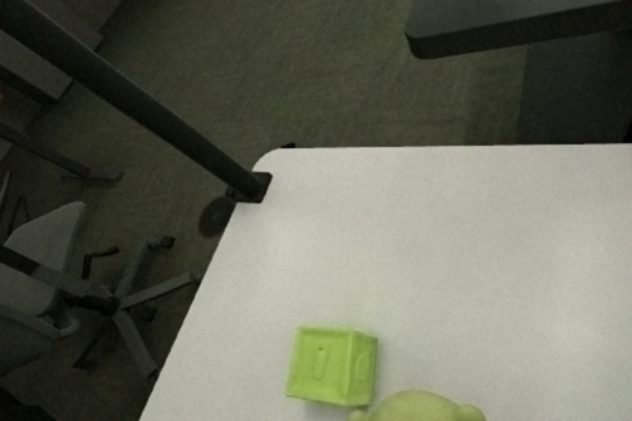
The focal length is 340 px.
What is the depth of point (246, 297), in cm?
39.8
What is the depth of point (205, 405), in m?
0.357
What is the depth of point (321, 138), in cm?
158.8
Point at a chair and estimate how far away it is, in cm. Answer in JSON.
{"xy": [3, 287], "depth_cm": 127.6}
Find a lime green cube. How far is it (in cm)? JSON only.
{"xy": [318, 365], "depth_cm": 26.7}
